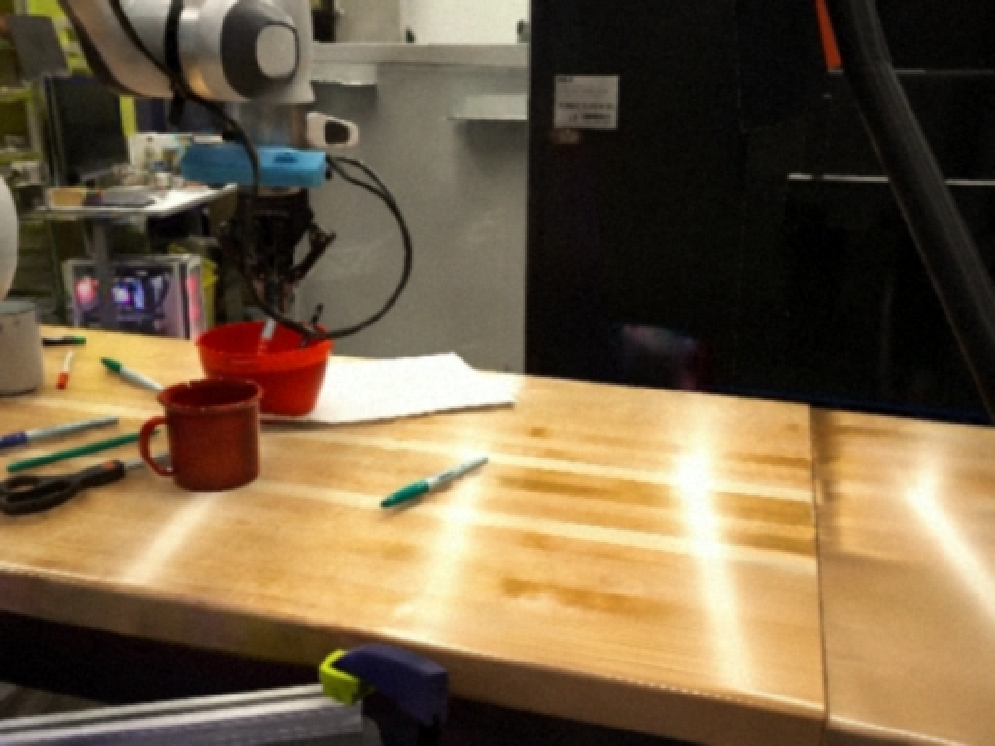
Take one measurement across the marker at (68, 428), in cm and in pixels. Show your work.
Actual size ≈ 9.0 cm
Opposite edges: (27, 437), (118, 419)
Size in the image = sqrt((118 - 27)^2 + (437 - 419)^2) = 93 px
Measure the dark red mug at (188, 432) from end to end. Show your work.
Actual size ≈ 10.2 cm
Opposite edges: (140, 430), (260, 436)
Size in the image = sqrt((260 - 140)^2 + (436 - 430)^2) = 120 px
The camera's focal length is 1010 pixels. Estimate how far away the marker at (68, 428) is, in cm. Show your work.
Depth = focal length * actual size / size in the image = 1010 * 9.0 / 93 = 97.7 cm
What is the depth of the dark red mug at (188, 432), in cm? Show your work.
Depth = focal length * actual size / size in the image = 1010 * 10.2 / 120 = 85.8 cm
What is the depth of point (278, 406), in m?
1.033
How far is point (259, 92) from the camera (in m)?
0.920
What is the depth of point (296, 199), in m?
1.031
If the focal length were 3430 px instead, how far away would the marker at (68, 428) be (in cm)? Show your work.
Depth = focal length * actual size / size in the image = 3430 * 9.0 / 93 = 331.9 cm
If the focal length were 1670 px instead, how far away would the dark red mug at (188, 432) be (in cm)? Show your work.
Depth = focal length * actual size / size in the image = 1670 * 10.2 / 120 = 141.9 cm
